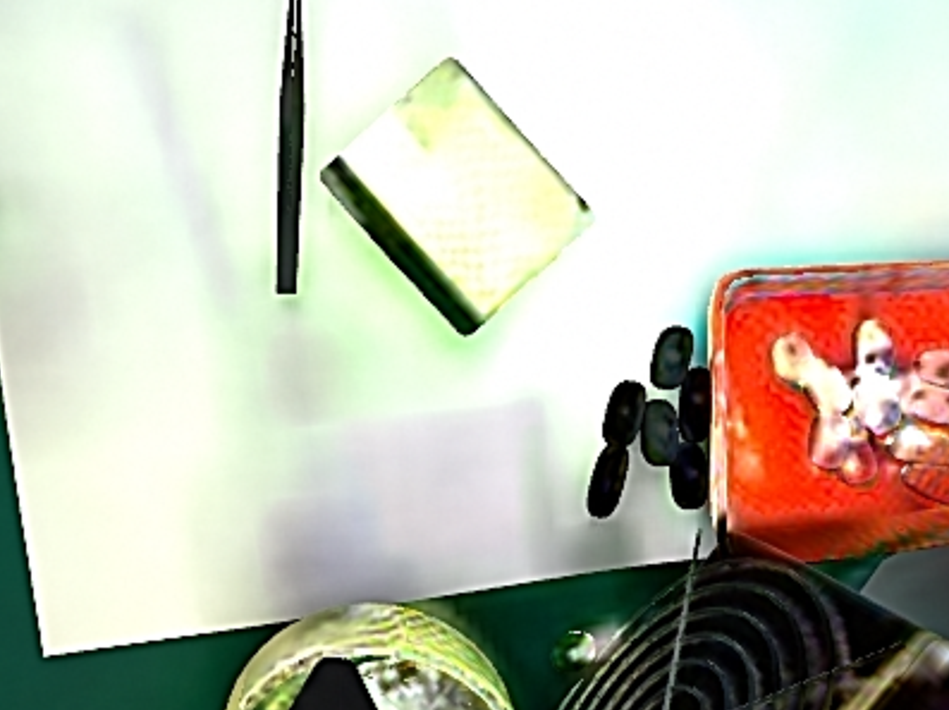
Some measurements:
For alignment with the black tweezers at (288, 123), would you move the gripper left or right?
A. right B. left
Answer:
B
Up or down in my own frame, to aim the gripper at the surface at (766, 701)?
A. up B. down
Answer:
B
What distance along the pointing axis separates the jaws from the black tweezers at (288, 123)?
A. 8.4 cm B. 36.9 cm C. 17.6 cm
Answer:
C
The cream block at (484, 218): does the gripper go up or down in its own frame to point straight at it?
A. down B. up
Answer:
B
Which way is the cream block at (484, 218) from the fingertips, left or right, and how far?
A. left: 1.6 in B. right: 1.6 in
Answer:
B
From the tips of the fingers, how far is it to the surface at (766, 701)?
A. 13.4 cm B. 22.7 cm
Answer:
A
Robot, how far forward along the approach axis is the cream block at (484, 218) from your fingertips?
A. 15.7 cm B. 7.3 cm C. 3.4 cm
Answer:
A
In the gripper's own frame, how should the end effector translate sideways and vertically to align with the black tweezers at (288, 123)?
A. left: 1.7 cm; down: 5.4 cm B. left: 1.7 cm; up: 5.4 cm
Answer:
B
